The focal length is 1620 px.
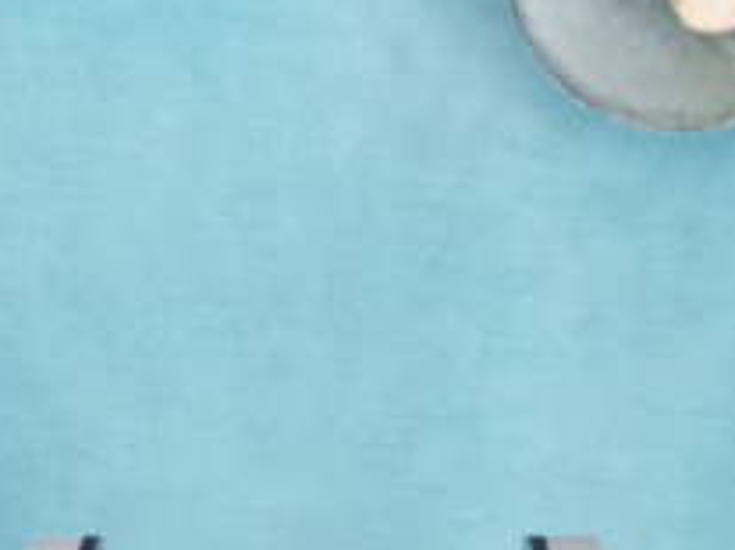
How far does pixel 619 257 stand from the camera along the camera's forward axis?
0.988 feet

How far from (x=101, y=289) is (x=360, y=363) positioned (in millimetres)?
51

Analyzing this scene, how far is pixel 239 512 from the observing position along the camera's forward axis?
0.324 m

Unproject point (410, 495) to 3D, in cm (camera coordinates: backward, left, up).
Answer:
(-32.4, -0.8, -4.3)

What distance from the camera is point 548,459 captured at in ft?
1.053

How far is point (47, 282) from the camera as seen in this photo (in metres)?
0.299

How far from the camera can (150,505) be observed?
1.059 feet

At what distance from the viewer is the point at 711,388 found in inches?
12.39

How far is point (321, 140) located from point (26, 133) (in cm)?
5.3

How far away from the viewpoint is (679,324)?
0.308 m

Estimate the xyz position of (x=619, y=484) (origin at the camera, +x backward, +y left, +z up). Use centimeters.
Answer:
(-32.4, -4.9, -4.1)

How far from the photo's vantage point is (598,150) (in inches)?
11.47

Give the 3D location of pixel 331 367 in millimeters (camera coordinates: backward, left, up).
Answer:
(-310, 7, -17)

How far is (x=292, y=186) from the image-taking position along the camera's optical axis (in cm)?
29.2
